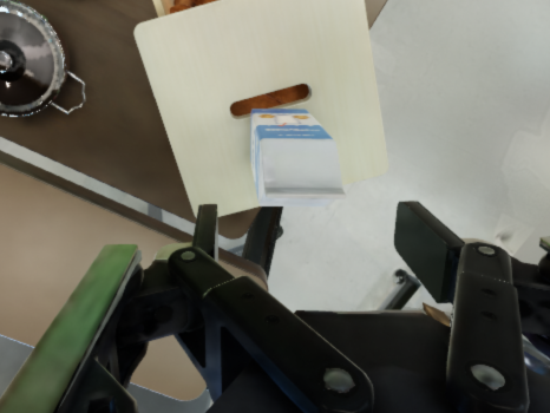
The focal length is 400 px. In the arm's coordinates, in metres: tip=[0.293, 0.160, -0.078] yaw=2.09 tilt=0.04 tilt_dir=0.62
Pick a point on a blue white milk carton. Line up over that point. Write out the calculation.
Blue white milk carton: pixel (283, 146)
Spot straight below the gripper: (296, 198)
Error right in the image ≈ -0.003 m
Error up in the image ≈ 0.017 m
Image right, in the arm's axes = (cos(yaw), sin(yaw)) = (cos(2.09), sin(2.09)) = (-0.496, 0.868)
Image up, in the arm's axes = (-sin(yaw), cos(yaw)) = (-0.868, -0.496)
Move = error right × image right + error up × image up = -0.003 × (-0.496, 0.868) + 0.017 × (-0.868, -0.496) = (-0.013, -0.011) m
Goal = tip + move = (0.293, 0.160) + (-0.013, -0.011) = (0.280, 0.149) m
Length of the move = √((-0.013)² + (-0.011)²) = 0.017 m
Lined up before moving (within 0.02 m)? 0.017 < 0.02, so yes
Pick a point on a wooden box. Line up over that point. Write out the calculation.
Wooden box: pixel (316, 24)
Spot straight below the gripper: (296, 198)
Error right in the image ≈ 0.028 m
Error up in the image ≈ 0.074 m
Image right, in the arm's axes = (cos(yaw), sin(yaw)) = (cos(2.09), sin(2.09)) = (-0.496, 0.868)
Image up, in the arm's axes = (-sin(yaw), cos(yaw)) = (-0.868, -0.496)
Move = error right × image right + error up × image up = 0.028 × (-0.496, 0.868) + 0.074 × (-0.868, -0.496) = (-0.078, -0.012) m
Goal = tip + move = (0.293, 0.160) + (-0.078, -0.012) = (0.215, 0.148) m
Length of the move = √((-0.078)² + (-0.012)²) = 0.079 m
Lined up before moving (within 0.02 m)? 0.079 ≥ 0.02, so no
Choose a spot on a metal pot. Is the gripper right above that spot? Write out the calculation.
Metal pot: pixel (83, 92)
Spot straight below the gripper: (296, 198)
Error right in the image ≈ -0.161 m
Error up in the image ≈ 0.016 m
Image right, in the arm's axes = (cos(yaw), sin(yaw)) = (cos(2.09), sin(2.09)) = (-0.496, 0.868)
Image up, in the arm's axes = (-sin(yaw), cos(yaw)) = (-0.868, -0.496)
Move = error right × image right + error up × image up = -0.161 × (-0.496, 0.868) + 0.016 × (-0.868, -0.496) = (0.066, -0.148) m
Goal = tip + move = (0.293, 0.160) + (0.066, -0.148) = (0.359, 0.012) m
Length of the move = √(0.066² + (-0.148)²) = 0.162 m
Lined up (within 0.02 m)? 0.162 ≥ 0.02, so no
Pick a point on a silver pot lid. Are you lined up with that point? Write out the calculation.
Silver pot lid: pixel (6, 79)
Spot straight below the gripper: (296, 198)
Error right in the image ≈ -0.222 m
Error up in the image ≈ 0.030 m
Image right, in the arm's axes = (cos(yaw), sin(yaw)) = (cos(2.09), sin(2.09)) = (-0.496, 0.868)
Image up, in the arm's axes = (-sin(yaw), cos(yaw)) = (-0.868, -0.496)
Move = error right × image right + error up × image up = -0.222 × (-0.496, 0.868) + 0.030 × (-0.868, -0.496) = (0.084, -0.208) m
Goal = tip + move = (0.293, 0.160) + (0.084, -0.208) = (0.377, -0.048) m
Length of the move = √(0.084² + (-0.208)²) = 0.224 m
Lined up (within 0.02 m)? 0.224 ≥ 0.02, so no
